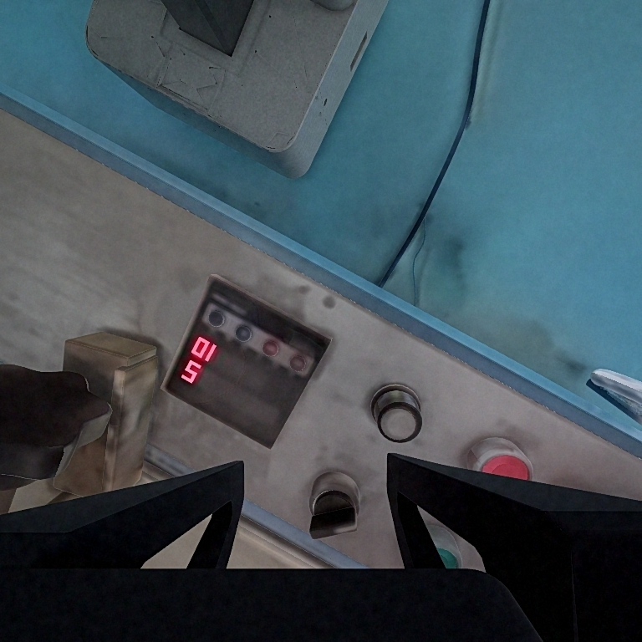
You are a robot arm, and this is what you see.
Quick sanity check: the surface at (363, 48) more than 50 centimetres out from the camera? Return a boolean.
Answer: true
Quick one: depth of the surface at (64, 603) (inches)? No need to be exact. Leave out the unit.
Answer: 1
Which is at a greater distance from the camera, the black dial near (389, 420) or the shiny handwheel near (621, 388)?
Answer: shiny handwheel
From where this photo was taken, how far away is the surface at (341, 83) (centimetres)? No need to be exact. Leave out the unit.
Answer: 70
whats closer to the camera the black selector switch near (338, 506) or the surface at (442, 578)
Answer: surface at (442, 578)
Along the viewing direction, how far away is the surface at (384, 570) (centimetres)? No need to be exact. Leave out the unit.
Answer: 3
